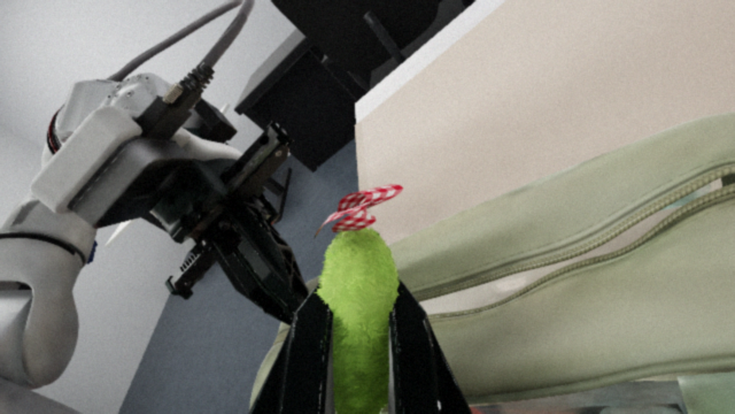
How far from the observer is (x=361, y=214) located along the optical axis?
100 millimetres

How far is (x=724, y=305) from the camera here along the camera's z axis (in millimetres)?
81

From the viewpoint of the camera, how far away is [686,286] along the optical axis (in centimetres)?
8.8

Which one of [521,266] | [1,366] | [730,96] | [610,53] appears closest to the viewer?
[521,266]

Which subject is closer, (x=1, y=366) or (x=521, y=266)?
(x=521, y=266)

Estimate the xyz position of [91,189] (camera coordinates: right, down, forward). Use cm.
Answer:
(-11.1, -0.7, 14.7)

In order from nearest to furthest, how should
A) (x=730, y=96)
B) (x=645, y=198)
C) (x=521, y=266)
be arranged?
1. (x=645, y=198)
2. (x=521, y=266)
3. (x=730, y=96)

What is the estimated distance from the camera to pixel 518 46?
48.1 centimetres

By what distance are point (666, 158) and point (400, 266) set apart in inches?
4.17

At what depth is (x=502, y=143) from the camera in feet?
1.29

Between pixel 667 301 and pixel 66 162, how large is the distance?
202mm

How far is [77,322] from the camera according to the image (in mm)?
292

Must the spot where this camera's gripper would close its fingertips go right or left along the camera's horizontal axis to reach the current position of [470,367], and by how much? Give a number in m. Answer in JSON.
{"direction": "right", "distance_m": 0.033}

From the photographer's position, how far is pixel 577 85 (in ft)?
1.21

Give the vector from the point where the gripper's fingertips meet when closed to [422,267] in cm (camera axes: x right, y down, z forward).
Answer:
(2.6, 0.7, 5.8)

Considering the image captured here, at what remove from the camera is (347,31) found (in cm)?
134.2

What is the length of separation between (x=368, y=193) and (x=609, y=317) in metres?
0.07

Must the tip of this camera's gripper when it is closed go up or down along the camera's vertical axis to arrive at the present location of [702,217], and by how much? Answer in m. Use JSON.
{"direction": "up", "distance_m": 0.017}

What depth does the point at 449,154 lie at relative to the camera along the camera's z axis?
44.4 cm

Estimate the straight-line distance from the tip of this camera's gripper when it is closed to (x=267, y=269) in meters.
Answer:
0.09

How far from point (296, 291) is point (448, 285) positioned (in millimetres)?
86

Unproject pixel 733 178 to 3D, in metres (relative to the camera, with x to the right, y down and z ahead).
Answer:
(0.143, -0.011, 0.142)

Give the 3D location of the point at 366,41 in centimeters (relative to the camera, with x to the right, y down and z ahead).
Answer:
(-0.2, -62.1, 137.5)

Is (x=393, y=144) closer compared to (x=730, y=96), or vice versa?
(x=730, y=96)

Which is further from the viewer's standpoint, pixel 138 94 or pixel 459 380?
pixel 138 94

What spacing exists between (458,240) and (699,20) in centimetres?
34.2

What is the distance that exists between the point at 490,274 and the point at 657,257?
53 millimetres
